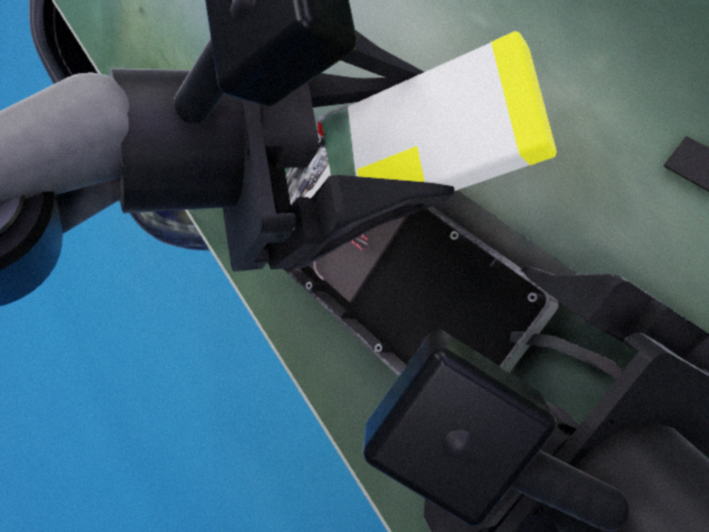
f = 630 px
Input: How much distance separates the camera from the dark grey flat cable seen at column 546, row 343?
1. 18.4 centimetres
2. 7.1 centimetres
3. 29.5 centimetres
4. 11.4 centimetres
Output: 3.
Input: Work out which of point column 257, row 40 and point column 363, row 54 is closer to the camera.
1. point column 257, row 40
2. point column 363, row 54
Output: 1.
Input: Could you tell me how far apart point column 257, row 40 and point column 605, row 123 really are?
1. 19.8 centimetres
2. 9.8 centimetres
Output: 1.
